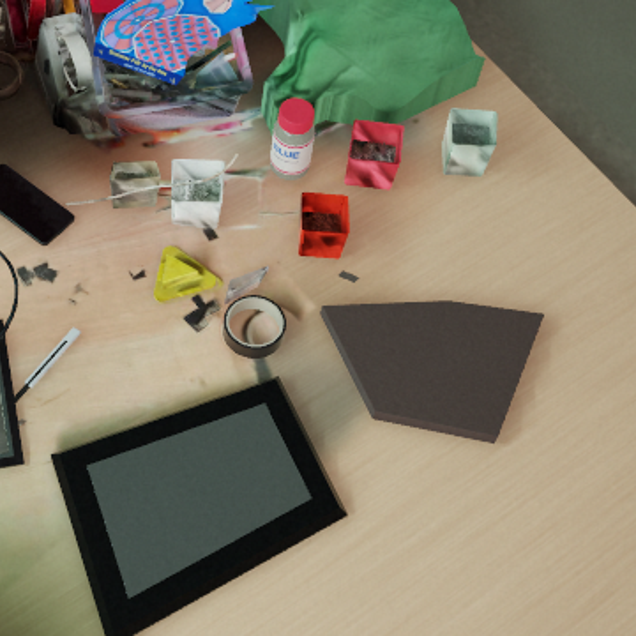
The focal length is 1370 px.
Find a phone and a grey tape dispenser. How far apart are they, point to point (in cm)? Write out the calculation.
Phone: at (4, 193), depth ≈ 204.6 cm
Grey tape dispenser: at (83, 110), depth ≈ 209.1 cm
Difference across the image ≈ 17.1 cm
Depth difference = 209.1 − 204.6 = 4.5 cm
Distance = √(difference across the image² + depth difference²) = √(17.1² + 4.5²) = 17.7 cm
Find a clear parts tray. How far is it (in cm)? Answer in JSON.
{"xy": [117, 115], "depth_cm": 205.4}
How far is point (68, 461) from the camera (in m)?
1.829
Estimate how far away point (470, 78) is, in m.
2.259
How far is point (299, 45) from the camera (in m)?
2.165
